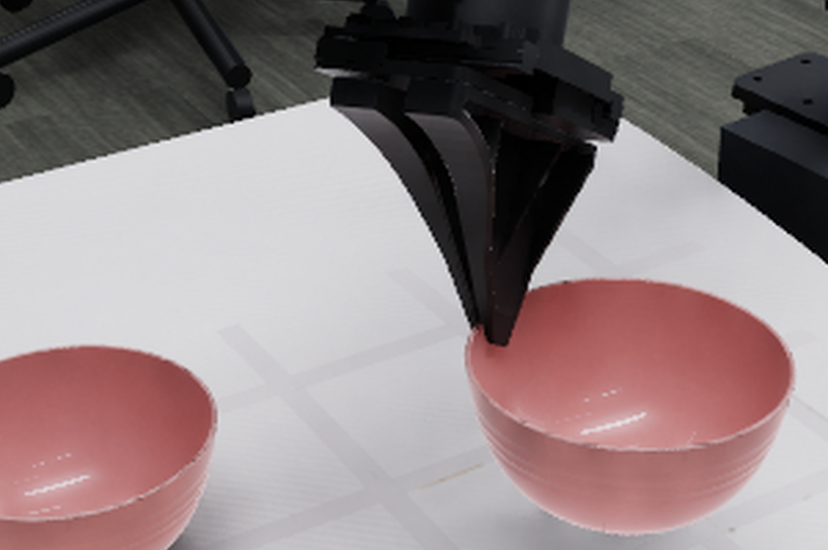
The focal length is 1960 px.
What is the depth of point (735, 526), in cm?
77.7
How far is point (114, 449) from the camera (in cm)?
79.6
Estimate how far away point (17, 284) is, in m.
0.95
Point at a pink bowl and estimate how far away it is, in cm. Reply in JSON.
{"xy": [598, 411], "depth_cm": 74.4}
